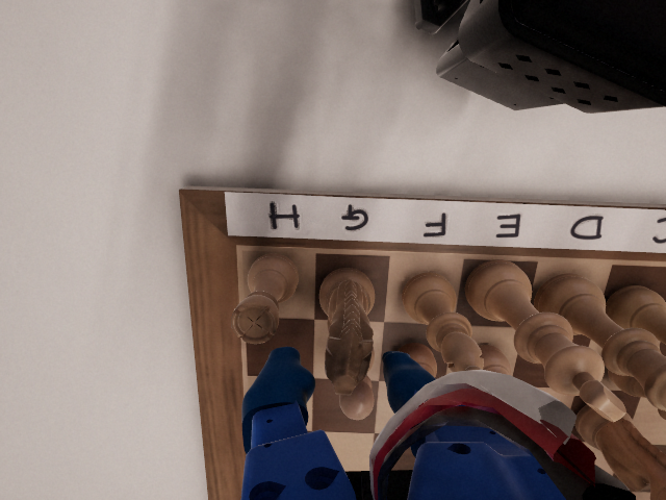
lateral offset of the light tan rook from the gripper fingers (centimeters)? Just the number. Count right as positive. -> -3.0
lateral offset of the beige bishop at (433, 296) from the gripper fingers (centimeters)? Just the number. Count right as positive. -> +4.7
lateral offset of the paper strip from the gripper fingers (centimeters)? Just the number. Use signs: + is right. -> +4.5
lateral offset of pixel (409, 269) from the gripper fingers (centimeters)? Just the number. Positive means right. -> +3.8
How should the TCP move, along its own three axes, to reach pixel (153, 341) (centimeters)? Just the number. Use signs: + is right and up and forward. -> -11.6, -3.7, +7.6
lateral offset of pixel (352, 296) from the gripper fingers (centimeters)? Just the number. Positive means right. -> +0.5
